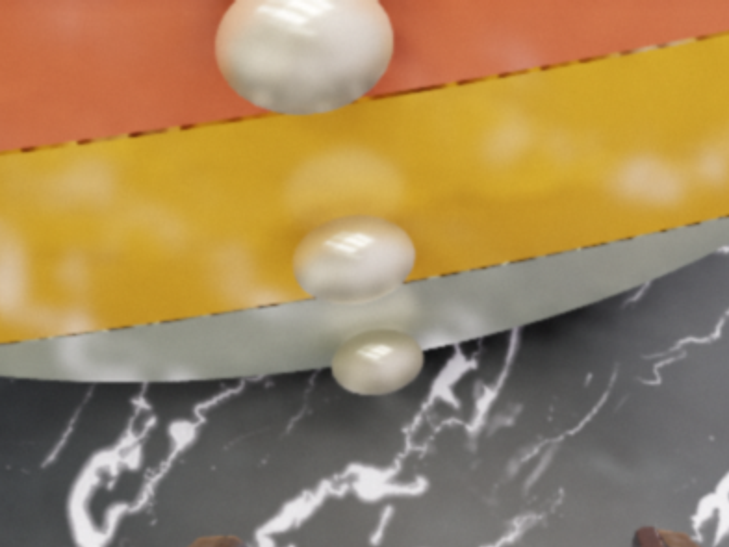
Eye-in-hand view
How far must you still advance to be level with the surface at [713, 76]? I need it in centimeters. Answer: Roughly 9.5 centimeters.
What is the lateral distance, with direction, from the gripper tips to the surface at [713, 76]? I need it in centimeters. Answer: Right 4.3 centimeters.
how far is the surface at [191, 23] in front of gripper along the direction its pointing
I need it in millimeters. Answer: Roughly 63 millimeters.
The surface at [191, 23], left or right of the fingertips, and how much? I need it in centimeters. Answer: Left 3.4 centimeters.
